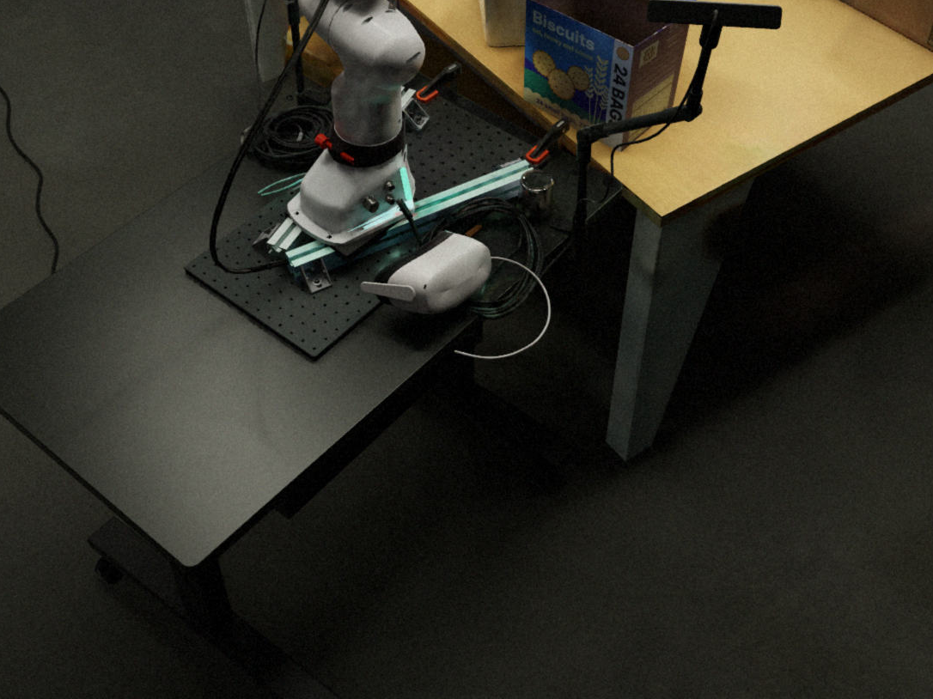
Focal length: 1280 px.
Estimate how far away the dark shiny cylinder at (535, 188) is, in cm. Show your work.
True size ≈ 9.2 cm
Opposite edges: (535, 169), (535, 223)
Size in the image = 223 - 169 = 54 px
Distance from the camera = focal length × true size / size in the image = 1280 × 9.2 / 54 = 218.1 cm
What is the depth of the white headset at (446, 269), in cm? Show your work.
True size ≈ 17.9 cm
Opposite edges: (390, 305), (485, 245)
Size in the image = √((485 - 390)² + (305 - 245)²) = 112 px
Distance from the camera = focal length × true size / size in the image = 1280 × 17.9 / 112 = 204.6 cm
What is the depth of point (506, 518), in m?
2.673
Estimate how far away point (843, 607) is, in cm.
254.2
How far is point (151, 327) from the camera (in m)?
2.043
